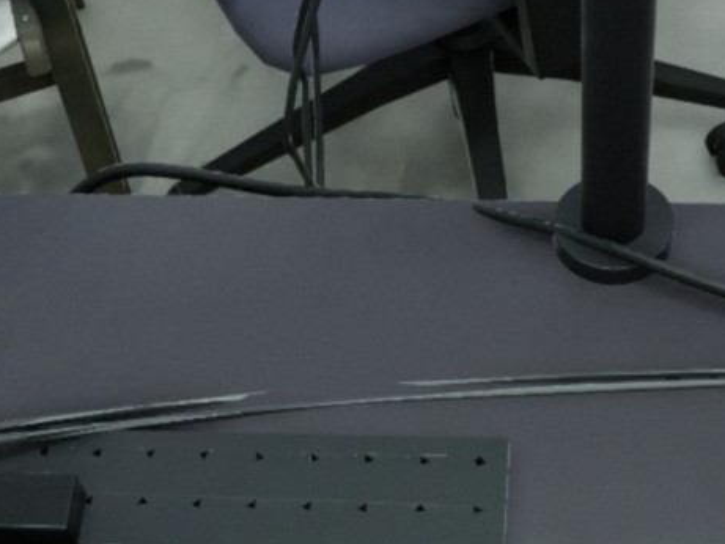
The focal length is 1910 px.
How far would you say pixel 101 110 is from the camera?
2.000 metres

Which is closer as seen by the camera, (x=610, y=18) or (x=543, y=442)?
(x=610, y=18)

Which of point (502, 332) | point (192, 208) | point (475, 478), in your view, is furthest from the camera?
point (192, 208)

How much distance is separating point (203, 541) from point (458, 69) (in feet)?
4.412

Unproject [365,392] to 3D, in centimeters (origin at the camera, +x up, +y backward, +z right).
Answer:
(-5.8, -91.8, 0.2)

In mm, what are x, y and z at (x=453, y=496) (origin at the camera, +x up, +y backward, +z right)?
(-102, -869, 42)

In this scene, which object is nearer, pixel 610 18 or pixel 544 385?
pixel 610 18

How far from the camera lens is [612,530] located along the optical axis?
86.3 centimetres

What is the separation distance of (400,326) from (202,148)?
142.2 centimetres

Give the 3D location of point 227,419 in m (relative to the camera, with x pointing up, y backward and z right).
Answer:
(-0.071, -0.915, -0.065)

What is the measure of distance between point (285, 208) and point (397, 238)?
0.204 ft

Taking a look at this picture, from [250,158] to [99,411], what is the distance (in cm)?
127.6

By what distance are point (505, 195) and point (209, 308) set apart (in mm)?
1159

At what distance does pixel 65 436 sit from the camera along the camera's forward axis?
2.958 ft

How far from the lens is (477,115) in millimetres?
2126

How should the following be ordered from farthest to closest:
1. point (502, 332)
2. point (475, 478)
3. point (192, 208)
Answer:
point (192, 208), point (502, 332), point (475, 478)

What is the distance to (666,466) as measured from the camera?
88.0 cm

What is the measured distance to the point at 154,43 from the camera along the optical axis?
2.445 meters

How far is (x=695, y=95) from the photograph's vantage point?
2171mm

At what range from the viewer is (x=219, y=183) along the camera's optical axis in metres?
1.013

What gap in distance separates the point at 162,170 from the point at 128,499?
0.202 meters

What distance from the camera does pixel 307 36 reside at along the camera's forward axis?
938 millimetres
